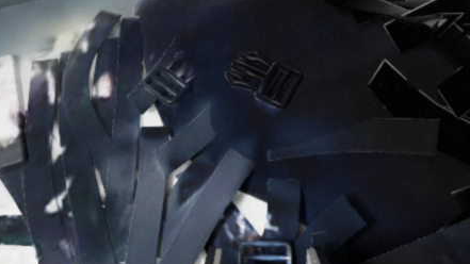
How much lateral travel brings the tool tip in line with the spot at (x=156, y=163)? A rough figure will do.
Left by 7 cm.
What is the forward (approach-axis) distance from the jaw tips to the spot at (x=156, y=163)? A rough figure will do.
7 cm.
